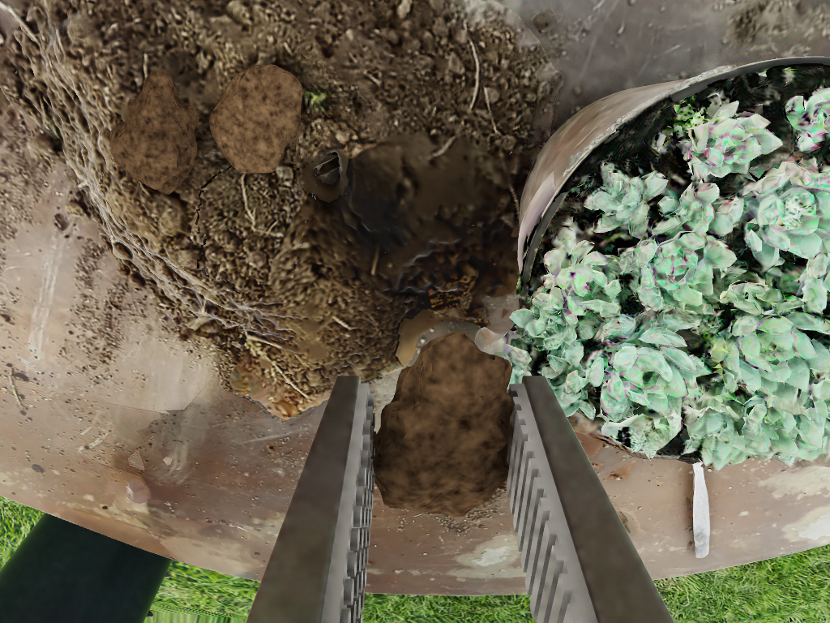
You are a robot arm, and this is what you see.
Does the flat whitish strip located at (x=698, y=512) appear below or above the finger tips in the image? In the image, the flat whitish strip located at (x=698, y=512) is below the finger tips.
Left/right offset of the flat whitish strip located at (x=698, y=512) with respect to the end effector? Something like 20.6 centimetres to the right.
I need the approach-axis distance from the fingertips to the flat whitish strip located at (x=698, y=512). The flat whitish strip located at (x=698, y=512): 17.1 centimetres.
